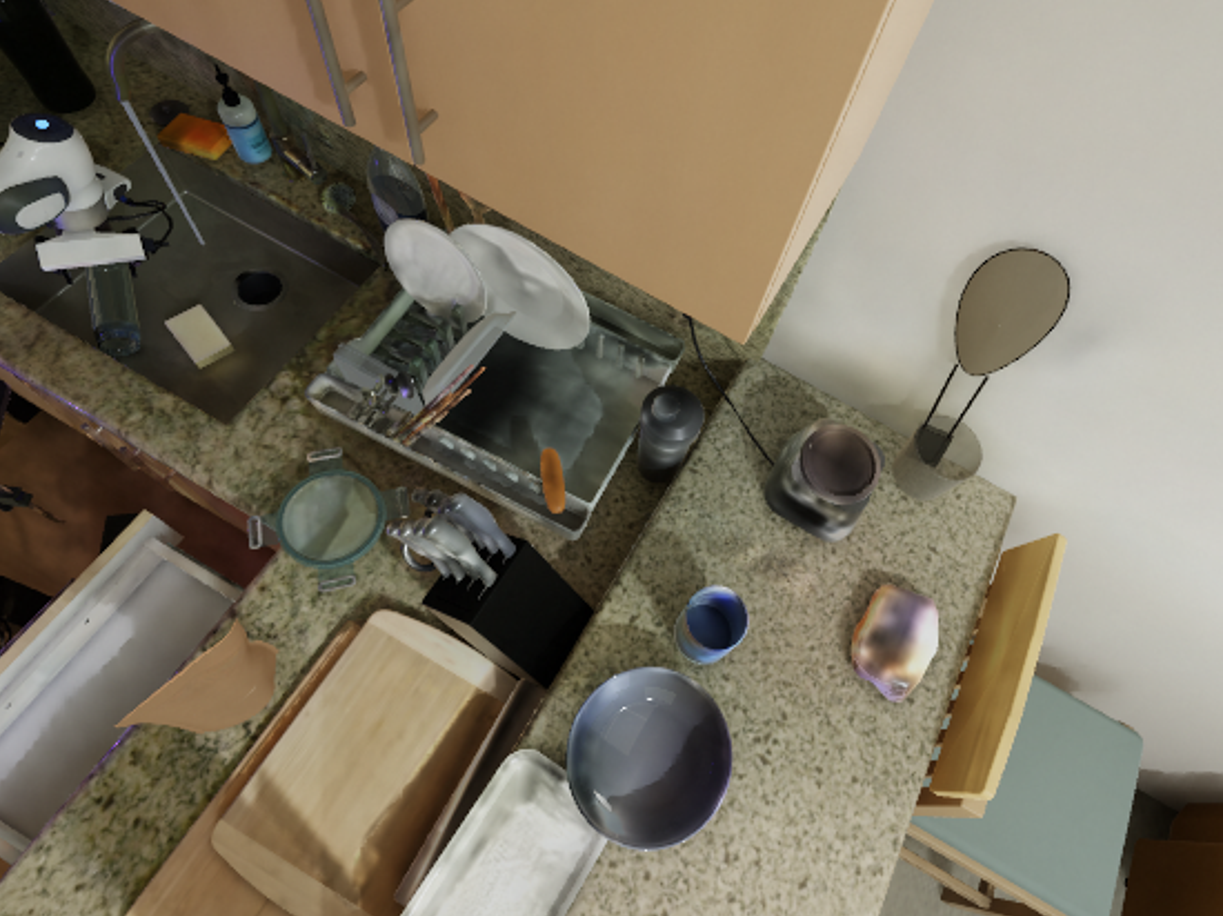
Am I right that the bowl @ (681, 754) is wider than 50 centimetres? True or false? False
Find the depth of the knife @ (456, 545). Measure in centimetres. Number only. 95.1
